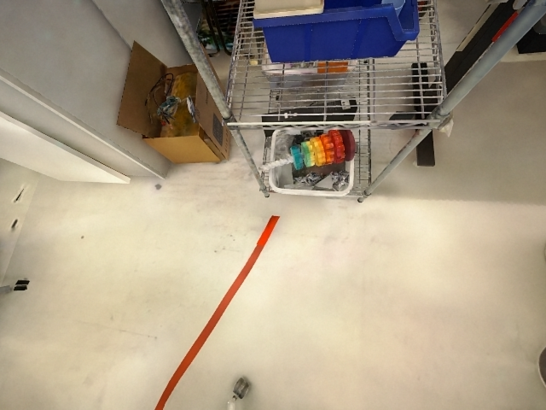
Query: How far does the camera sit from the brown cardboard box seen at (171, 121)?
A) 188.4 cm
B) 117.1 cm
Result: B) 117.1 cm
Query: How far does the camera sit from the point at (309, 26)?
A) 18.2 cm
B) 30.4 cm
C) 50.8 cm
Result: C) 50.8 cm
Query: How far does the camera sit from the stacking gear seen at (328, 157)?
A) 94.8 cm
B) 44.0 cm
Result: A) 94.8 cm
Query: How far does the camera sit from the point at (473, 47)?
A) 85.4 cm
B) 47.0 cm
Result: A) 85.4 cm
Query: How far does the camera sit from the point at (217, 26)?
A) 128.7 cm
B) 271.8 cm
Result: A) 128.7 cm
